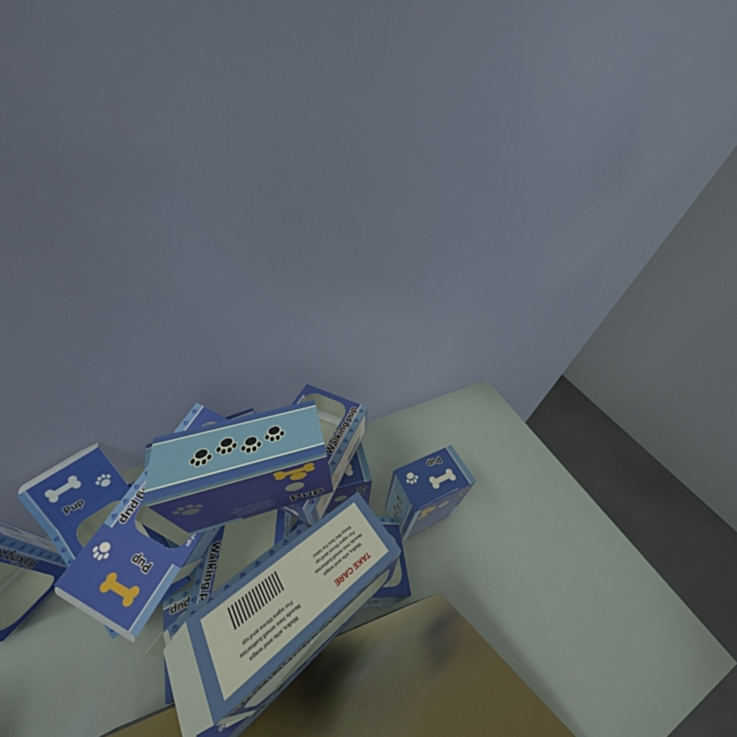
[request] Figure out whether pixel (280, 442) or the open ended box at (235, 636) is nearer the camera.
[reply] The open ended box at (235, 636)
[request] What's the difference between how far pixel (437, 459) is and how far pixel (311, 657) is from the camera in mm?
[reply] 174 mm
[request] Where along the depth axis is the leaning blue box at (197, 481), counting from the camera in mm?
[reply] 302 mm
[request] What distance separates pixel (414, 622) from the camera in mm?
[reply] 401 mm
